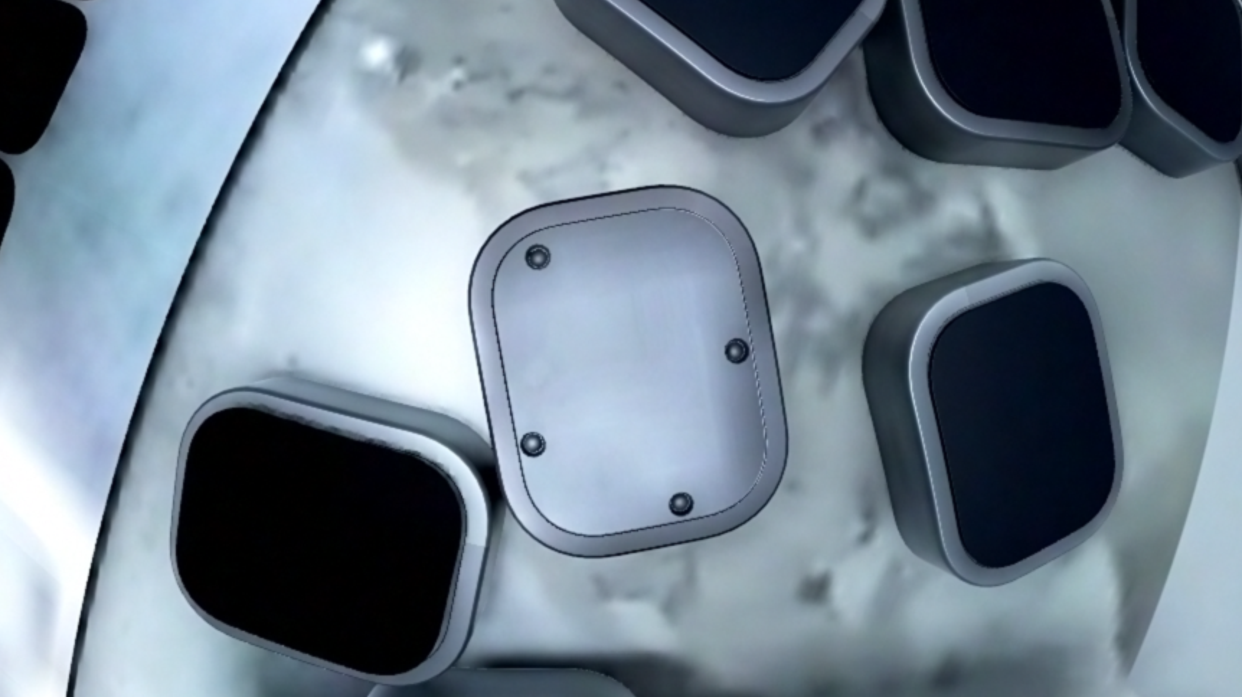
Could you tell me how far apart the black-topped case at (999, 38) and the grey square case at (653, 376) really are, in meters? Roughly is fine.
Approximately 0.10 m.
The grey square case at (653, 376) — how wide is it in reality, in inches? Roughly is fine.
Approximately 2 in.
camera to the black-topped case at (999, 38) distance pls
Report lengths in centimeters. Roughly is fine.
Approximately 11 cm.
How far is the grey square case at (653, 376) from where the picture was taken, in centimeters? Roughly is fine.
Approximately 12 cm.
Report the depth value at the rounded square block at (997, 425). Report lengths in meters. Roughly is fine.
Approximately 0.11 m.
